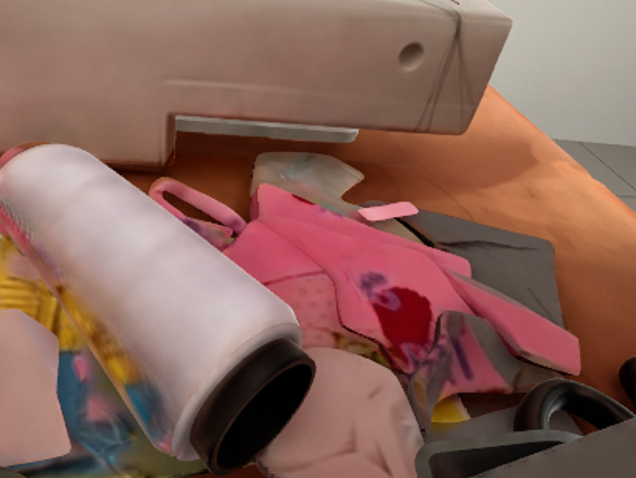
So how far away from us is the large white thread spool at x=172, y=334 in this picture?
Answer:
4.1 inches
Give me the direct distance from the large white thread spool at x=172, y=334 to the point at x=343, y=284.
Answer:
3.0 inches
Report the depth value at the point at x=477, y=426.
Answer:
6.3 inches
